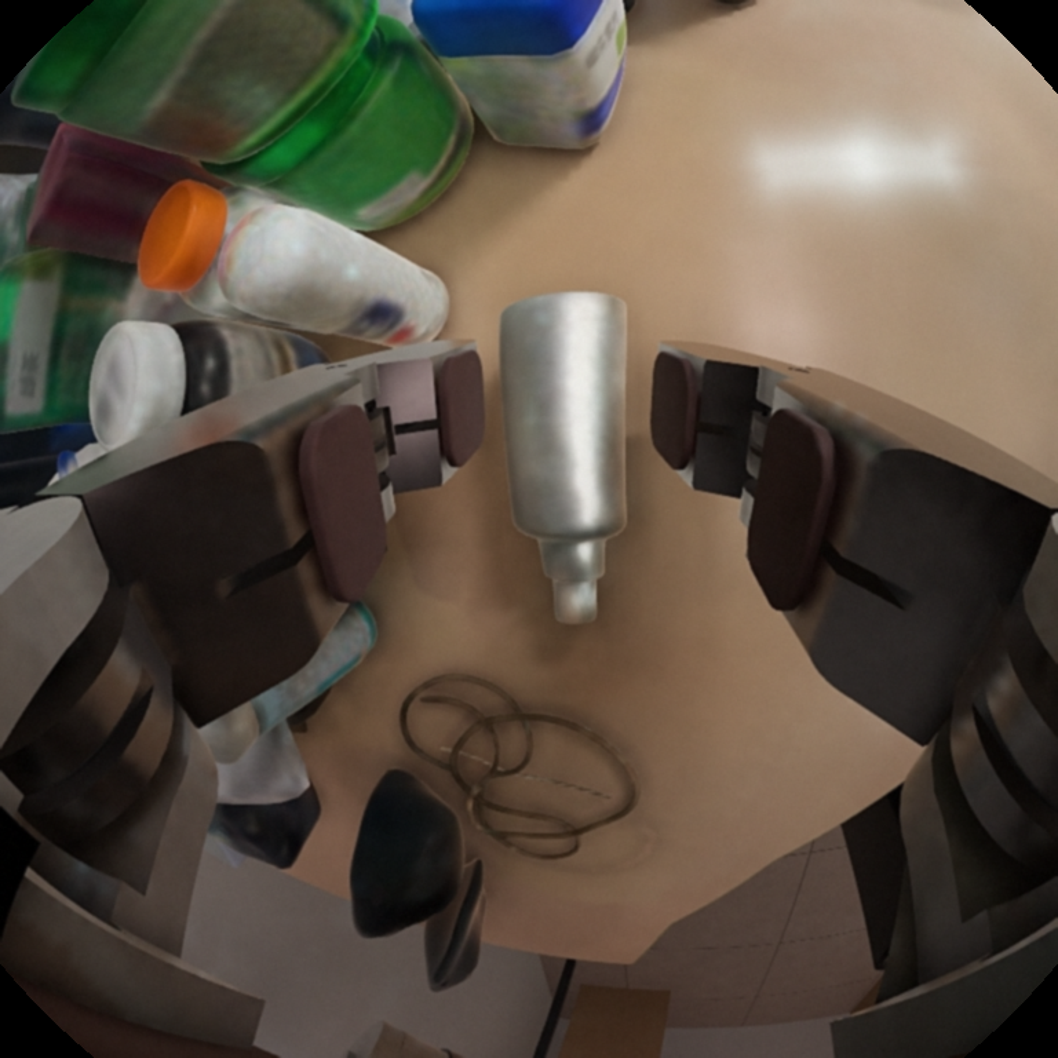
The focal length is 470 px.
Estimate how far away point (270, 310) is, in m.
0.11
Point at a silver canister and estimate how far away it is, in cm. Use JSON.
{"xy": [564, 436], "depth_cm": 15.1}
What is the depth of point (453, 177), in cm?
17.2
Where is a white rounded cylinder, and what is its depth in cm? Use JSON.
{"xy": [314, 263], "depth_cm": 10.9}
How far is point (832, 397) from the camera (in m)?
0.06
